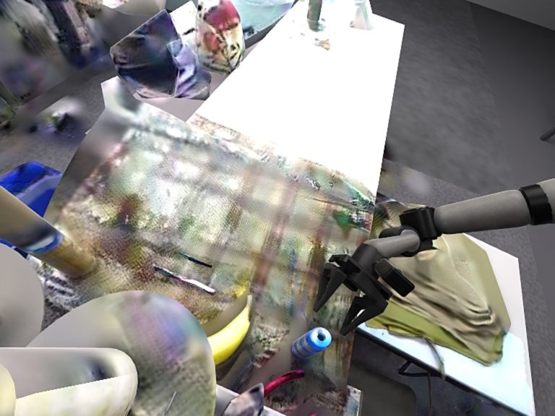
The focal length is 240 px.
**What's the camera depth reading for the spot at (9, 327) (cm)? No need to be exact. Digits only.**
17

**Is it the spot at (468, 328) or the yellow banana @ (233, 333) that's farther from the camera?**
spot at (468, 328)

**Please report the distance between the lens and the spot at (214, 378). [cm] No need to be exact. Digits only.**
16

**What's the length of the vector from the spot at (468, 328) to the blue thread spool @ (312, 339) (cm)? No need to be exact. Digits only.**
68

